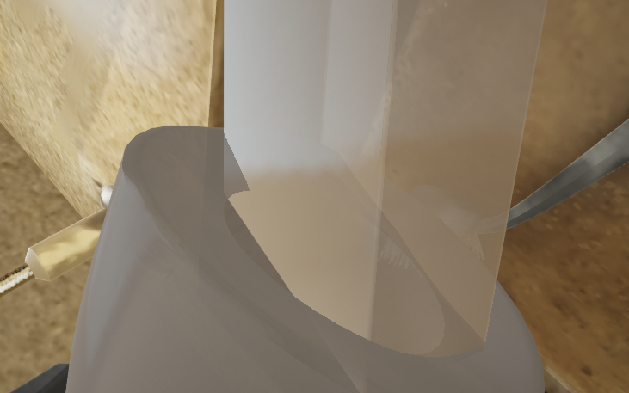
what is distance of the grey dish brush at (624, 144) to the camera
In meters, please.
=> 0.245
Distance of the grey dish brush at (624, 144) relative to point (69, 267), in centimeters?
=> 30.6
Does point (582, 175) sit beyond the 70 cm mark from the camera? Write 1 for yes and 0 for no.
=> 0
